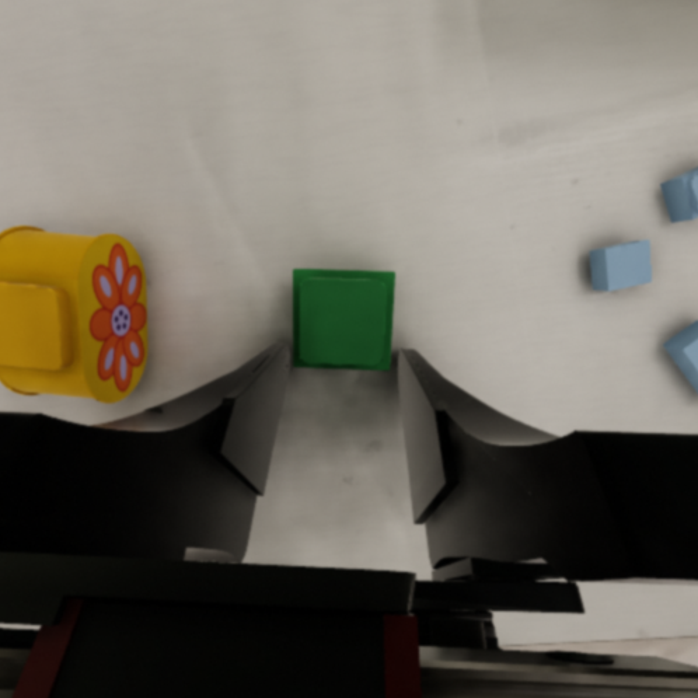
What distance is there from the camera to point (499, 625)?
0.606ft

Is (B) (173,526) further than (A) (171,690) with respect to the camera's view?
Yes

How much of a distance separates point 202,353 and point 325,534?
0.345 ft

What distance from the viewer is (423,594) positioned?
0.230ft

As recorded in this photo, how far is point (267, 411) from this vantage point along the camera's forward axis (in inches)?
4.77

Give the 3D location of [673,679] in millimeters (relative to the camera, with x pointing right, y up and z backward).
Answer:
(27, -28, -30)

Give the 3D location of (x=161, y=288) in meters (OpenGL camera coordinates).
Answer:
(-0.080, 0.026, -0.152)

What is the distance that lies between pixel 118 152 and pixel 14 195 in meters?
0.05

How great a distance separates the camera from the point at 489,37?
0.423ft

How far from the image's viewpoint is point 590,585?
17.8 centimetres

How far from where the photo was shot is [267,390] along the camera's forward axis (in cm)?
11.9

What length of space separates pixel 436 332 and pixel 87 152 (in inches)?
6.25

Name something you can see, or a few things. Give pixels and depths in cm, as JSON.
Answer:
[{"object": "green toy brick", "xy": [341, 338], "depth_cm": 11.1}, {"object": "yellow rounded toy brick", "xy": [84, 306], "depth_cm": 11.8}]

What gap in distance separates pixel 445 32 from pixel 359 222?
7.2 centimetres

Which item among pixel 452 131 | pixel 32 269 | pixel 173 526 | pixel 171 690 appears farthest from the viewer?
pixel 452 131

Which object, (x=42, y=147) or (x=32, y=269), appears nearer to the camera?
(x=32, y=269)

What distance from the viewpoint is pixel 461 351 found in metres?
0.15

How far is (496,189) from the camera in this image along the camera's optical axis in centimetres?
14.0
